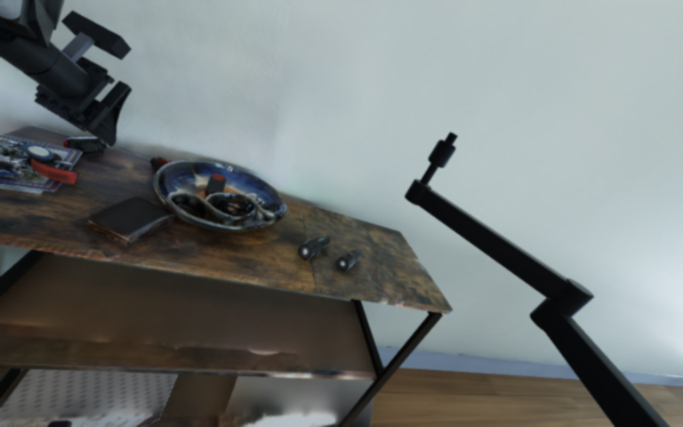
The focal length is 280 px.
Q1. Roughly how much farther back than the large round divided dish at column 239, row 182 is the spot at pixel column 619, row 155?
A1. ~29.0 cm

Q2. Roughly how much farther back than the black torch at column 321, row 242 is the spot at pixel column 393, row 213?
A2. ~30.4 cm

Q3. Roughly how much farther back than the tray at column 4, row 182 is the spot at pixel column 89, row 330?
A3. ~20.7 cm

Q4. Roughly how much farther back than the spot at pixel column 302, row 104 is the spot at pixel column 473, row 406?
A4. ~74.1 cm

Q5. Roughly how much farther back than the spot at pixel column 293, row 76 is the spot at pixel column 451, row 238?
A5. ~40.1 cm

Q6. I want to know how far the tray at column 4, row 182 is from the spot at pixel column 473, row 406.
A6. ~190.0 cm

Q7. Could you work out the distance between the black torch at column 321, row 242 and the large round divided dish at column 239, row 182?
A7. ~28.7 cm

